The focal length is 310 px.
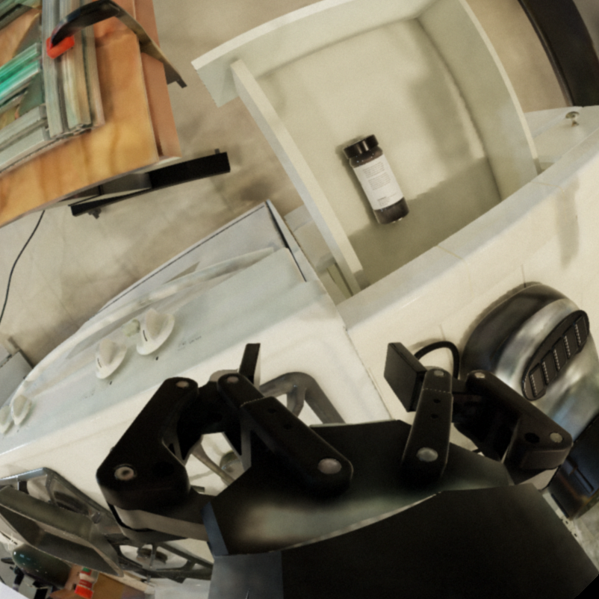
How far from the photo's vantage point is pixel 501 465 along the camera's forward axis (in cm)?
6.6

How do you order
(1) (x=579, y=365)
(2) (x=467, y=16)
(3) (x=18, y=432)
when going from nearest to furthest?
1. (1) (x=579, y=365)
2. (2) (x=467, y=16)
3. (3) (x=18, y=432)

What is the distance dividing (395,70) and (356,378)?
0.387m

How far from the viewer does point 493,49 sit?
0.751 ft

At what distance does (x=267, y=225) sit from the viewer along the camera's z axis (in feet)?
1.775

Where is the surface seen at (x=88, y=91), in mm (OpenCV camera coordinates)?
(-187, -184, 180)

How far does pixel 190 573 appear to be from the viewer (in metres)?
0.479

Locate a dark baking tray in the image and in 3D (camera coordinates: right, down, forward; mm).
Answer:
[33,512], at (-391, 346, 256)

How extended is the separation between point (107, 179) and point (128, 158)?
9.4 centimetres

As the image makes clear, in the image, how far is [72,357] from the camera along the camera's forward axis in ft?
1.672

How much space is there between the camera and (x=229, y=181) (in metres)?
1.017

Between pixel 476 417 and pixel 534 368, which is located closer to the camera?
pixel 476 417

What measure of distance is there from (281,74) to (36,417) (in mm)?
591

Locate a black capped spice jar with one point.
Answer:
(371, 174)

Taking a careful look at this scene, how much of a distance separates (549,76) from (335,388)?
77.50 inches

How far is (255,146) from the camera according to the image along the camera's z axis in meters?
0.980

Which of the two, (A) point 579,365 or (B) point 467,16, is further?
(B) point 467,16

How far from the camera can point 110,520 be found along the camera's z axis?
407 mm

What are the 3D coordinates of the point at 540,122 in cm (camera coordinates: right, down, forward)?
(53.6, -36.2, 43.7)
